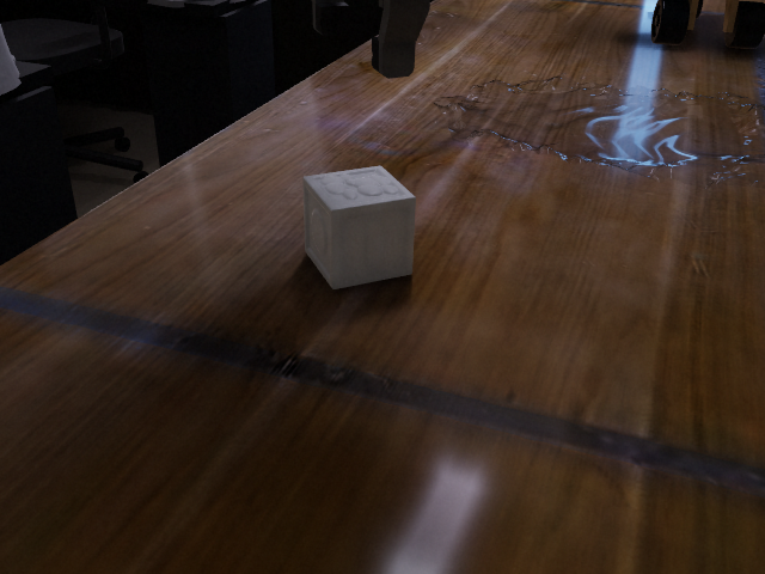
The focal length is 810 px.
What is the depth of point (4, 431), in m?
0.374
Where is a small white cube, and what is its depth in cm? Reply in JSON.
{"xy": [374, 212], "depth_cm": 47.5}
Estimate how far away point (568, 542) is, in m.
0.325
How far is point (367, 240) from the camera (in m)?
0.482
